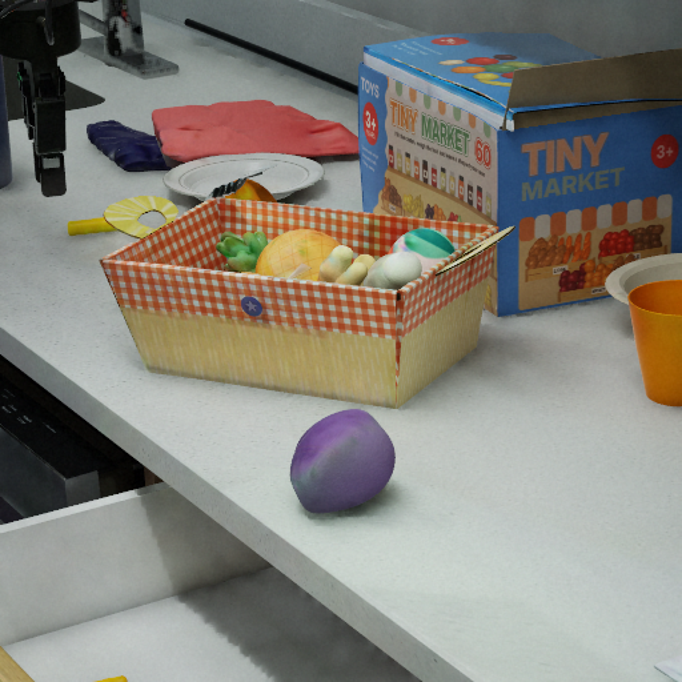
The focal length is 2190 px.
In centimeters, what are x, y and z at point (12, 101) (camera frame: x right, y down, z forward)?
(-42.4, -30.9, 283.5)

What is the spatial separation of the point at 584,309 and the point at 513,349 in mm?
109

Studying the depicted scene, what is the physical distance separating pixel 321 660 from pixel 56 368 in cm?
32.9

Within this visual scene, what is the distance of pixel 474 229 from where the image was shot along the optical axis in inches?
68.20

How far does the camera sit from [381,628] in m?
1.343

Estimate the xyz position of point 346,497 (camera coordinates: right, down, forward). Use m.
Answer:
(0.004, 0.104, 1.452)

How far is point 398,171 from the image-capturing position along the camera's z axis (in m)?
1.948

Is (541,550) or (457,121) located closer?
(541,550)

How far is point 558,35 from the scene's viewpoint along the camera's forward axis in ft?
7.140

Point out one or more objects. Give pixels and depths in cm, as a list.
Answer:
- purple toy (336, 445): 144.3 cm
- dark blue cloth (136, 153): 228.4 cm
- checkered basket (295, 356): 165.4 cm
- pink cloth (184, 127): 229.2 cm
- yellow cylinder (100, 227): 207.0 cm

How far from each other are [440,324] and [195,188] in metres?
0.587

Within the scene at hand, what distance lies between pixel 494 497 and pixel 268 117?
0.943 m

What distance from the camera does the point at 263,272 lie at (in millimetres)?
1741

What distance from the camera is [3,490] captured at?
6.052ft

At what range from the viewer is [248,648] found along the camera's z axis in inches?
64.37

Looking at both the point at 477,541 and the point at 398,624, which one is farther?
the point at 477,541

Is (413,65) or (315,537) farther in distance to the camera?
(413,65)

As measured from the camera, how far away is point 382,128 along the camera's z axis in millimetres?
1964
